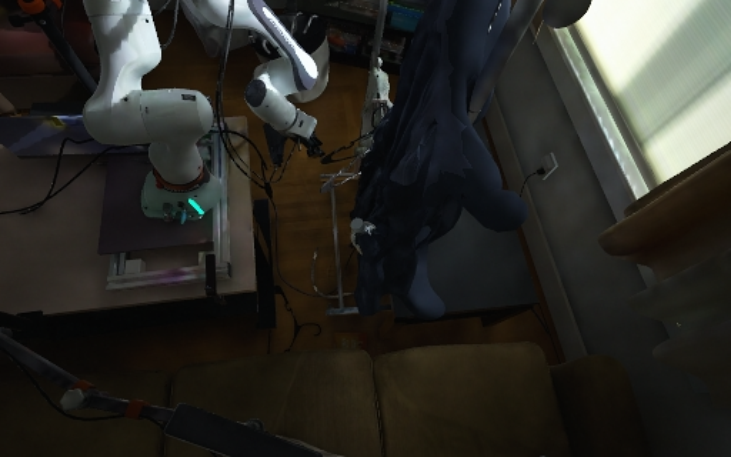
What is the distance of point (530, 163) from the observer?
1.973 metres

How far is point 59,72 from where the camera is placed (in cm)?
185.0

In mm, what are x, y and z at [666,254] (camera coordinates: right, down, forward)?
(901, 79, 1148)

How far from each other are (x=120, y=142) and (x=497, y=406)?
130.8 centimetres

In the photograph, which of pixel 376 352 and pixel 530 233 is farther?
pixel 530 233

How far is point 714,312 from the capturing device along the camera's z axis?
1.028m

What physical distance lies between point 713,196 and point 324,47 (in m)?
1.855

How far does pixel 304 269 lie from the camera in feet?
6.133

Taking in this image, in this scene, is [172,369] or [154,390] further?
[172,369]

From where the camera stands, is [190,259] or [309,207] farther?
[309,207]

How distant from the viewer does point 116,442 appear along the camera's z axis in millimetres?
1128

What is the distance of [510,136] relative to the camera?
213.8 centimetres

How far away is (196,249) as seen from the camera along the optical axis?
1116mm

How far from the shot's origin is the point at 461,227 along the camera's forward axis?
1531 millimetres

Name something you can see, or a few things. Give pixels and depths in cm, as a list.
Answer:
- cloth [383,86]: 122.2 cm
- dark blue garment [444,53]: 44.9 cm

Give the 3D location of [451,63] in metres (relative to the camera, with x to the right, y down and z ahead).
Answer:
(0.098, -0.188, 0.436)

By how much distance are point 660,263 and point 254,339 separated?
155.1cm

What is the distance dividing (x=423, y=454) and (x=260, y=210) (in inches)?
48.70
